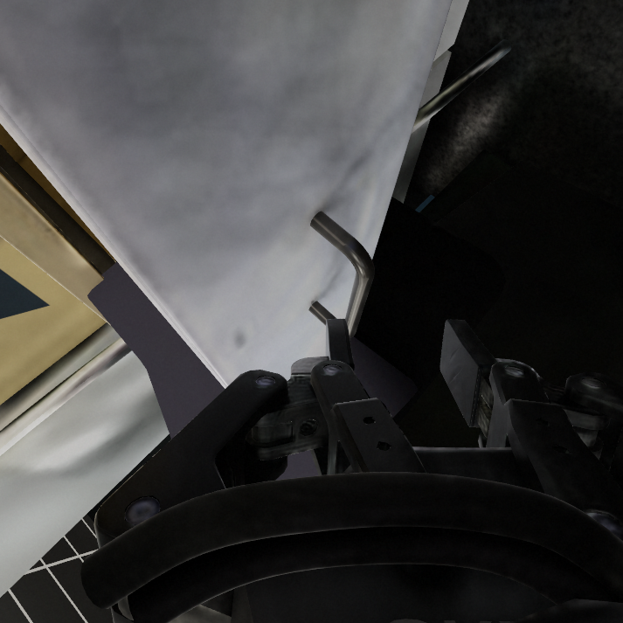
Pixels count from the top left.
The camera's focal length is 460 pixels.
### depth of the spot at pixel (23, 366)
Close to 0.678 m.

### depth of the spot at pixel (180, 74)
Close to 0.090 m.

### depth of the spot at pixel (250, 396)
Close to 0.113 m.

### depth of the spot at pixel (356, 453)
Close to 0.088 m.

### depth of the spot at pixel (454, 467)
Close to 0.093 m.

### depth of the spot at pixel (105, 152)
Close to 0.089 m.

